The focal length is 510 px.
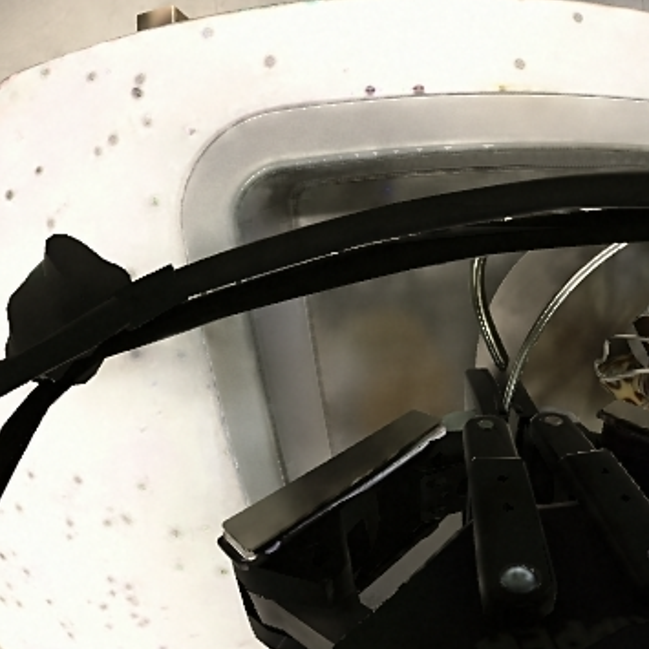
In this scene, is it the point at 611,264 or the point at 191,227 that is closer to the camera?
the point at 191,227

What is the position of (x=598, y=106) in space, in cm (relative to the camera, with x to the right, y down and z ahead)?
(6.9, -5.9, 11.3)

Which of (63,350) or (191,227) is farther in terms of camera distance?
(191,227)

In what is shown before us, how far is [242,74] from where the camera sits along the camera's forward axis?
11.6 centimetres

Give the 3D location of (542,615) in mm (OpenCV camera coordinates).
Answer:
(32, 44, 63)

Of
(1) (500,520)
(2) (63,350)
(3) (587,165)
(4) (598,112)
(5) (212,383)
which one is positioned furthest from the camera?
(3) (587,165)

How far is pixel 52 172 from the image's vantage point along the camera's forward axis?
0.406ft

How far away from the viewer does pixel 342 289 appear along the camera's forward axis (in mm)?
203

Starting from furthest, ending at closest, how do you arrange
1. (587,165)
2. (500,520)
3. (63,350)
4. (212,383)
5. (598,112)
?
(587,165) → (212,383) → (598,112) → (500,520) → (63,350)

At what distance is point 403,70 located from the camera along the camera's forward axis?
11.5 centimetres

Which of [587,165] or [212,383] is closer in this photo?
[212,383]

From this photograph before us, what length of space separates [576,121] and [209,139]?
0.305 feet

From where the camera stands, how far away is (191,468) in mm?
153

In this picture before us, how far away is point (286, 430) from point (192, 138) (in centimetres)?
8.9

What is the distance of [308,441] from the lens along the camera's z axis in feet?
0.60

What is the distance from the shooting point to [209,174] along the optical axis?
0.402 ft

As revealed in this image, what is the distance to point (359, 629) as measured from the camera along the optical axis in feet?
0.23

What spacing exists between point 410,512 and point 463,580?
3.9 cm

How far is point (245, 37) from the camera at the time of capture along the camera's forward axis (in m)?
0.11

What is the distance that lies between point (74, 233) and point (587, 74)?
0.14 m

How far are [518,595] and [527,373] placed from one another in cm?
14.6

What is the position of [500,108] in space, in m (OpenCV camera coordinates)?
(0.042, -0.055, 0.115)

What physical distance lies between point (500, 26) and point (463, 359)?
0.14 meters
